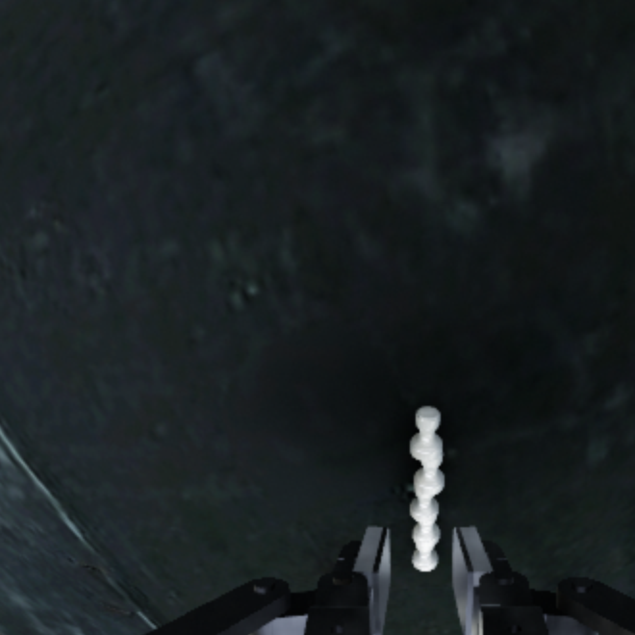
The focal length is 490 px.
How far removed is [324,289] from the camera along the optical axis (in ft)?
0.44

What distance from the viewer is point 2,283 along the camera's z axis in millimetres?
150

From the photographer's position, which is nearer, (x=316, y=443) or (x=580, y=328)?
(x=580, y=328)

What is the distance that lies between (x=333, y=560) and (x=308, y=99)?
6.95 inches

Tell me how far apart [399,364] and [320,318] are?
27mm

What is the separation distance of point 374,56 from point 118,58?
6.5 centimetres

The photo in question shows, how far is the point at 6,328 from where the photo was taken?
0.520 feet

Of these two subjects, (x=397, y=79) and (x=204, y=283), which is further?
(x=204, y=283)

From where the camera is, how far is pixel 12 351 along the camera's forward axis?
163mm

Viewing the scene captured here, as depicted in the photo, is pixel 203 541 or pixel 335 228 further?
pixel 203 541

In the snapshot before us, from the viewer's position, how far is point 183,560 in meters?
0.21

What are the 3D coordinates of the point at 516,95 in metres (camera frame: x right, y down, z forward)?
(0.042, -0.055, 0.101)

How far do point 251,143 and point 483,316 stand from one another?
7.7cm

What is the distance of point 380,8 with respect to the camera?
0.322ft

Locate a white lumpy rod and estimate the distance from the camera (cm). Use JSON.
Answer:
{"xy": [422, 557], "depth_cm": 17.2}

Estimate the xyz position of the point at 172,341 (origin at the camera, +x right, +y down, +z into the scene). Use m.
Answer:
(-0.046, 0.006, 0.150)

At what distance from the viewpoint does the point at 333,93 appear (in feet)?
0.36

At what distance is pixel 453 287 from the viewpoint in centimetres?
12.7
